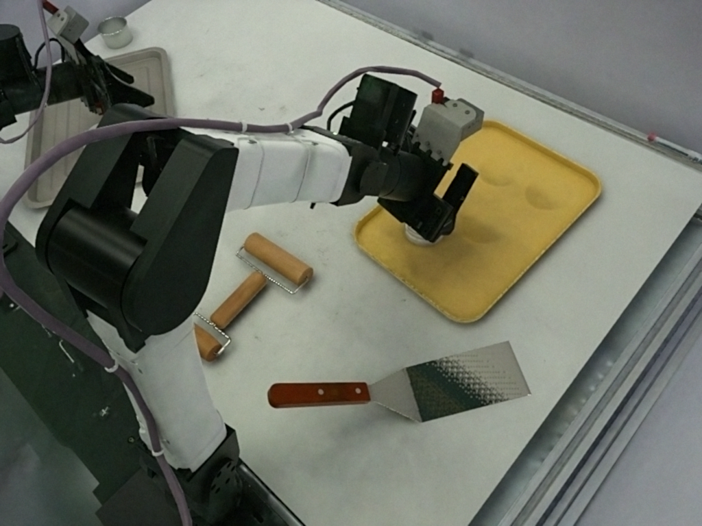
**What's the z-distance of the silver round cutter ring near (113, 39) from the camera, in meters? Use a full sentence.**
From the viewpoint of this photo, the silver round cutter ring near (113, 39) is 1.121 meters away.

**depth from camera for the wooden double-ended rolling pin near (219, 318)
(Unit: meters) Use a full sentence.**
Measured from the camera, the wooden double-ended rolling pin near (219, 318) is 0.743 meters away.

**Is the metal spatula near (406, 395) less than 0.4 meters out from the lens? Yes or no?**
No

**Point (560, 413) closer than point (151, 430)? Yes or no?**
No

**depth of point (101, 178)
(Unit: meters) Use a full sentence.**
The depth of point (101, 178) is 0.354 meters.

